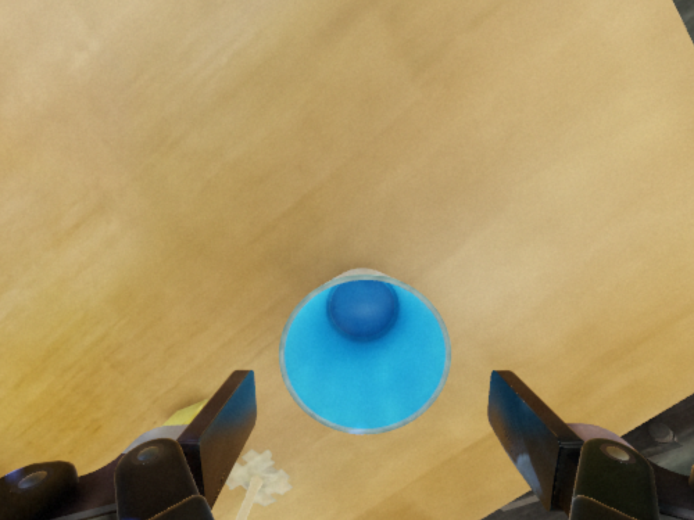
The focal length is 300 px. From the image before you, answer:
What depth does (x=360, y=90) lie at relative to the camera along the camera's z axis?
19.7cm

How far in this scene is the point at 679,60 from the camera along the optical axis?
0.612 feet

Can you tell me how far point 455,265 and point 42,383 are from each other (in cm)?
32.2

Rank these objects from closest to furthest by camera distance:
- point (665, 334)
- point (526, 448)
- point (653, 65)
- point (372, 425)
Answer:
point (526, 448) < point (372, 425) < point (653, 65) < point (665, 334)

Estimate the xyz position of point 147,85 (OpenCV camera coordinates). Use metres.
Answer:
(-0.123, -0.107, 0.202)

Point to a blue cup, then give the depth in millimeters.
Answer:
(364, 325), 213 millimeters

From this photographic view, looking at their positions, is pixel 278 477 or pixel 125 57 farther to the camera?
pixel 278 477

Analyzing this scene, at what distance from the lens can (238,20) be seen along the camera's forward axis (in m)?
0.195

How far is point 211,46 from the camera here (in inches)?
7.79

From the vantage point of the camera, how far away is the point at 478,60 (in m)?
0.192

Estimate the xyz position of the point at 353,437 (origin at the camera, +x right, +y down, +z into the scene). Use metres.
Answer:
(0.006, 0.142, 0.229)

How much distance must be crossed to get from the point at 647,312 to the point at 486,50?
0.212 m

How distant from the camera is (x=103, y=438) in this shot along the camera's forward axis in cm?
23.8

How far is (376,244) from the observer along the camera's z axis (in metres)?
0.209

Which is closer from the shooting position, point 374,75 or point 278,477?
point 374,75

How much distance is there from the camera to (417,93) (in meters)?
0.196

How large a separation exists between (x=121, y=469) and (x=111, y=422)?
24.0cm

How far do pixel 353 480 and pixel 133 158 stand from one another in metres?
0.286
